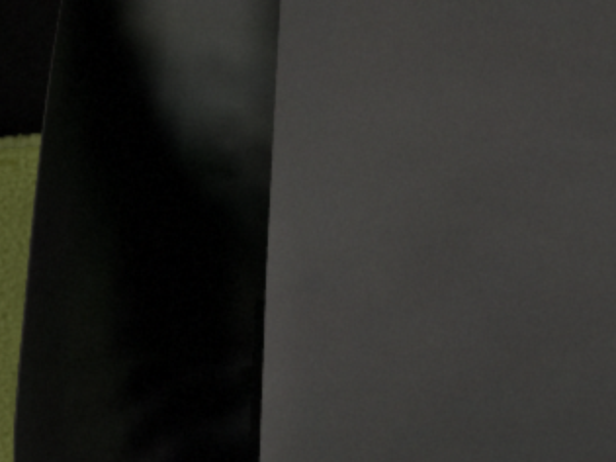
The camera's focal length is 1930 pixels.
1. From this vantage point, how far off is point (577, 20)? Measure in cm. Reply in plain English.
The camera sees point (577, 20) at a depth of 14.5 cm.
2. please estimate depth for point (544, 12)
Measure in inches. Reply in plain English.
Point (544, 12) appears at a camera distance of 5.8 in.
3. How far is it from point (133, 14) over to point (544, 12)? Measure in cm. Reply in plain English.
Straight-line distance, point (133, 14) to point (544, 12): 3.5 cm.
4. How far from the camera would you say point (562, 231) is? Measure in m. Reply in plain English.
From where the picture was taken, point (562, 231) is about 0.140 m away.
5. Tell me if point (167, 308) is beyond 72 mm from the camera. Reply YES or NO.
YES
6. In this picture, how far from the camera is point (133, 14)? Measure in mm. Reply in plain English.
Point (133, 14) has a depth from the camera of 160 mm.
